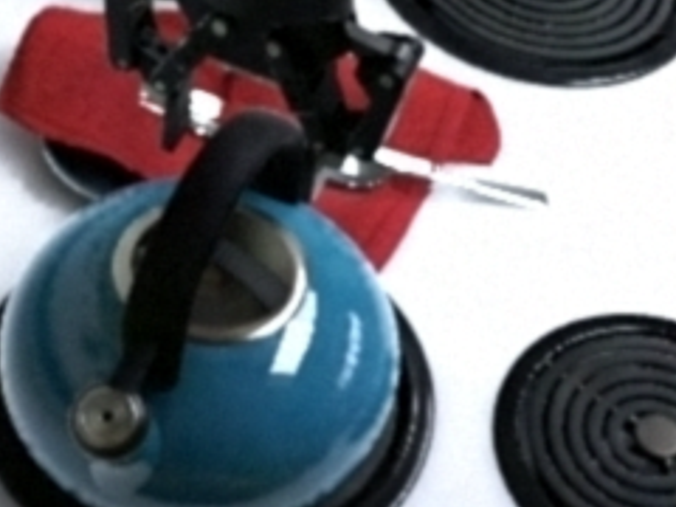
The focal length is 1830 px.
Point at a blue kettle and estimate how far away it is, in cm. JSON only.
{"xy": [178, 415], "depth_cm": 86.6}
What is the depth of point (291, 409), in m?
0.88
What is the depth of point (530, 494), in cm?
100.0
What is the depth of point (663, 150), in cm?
121.3
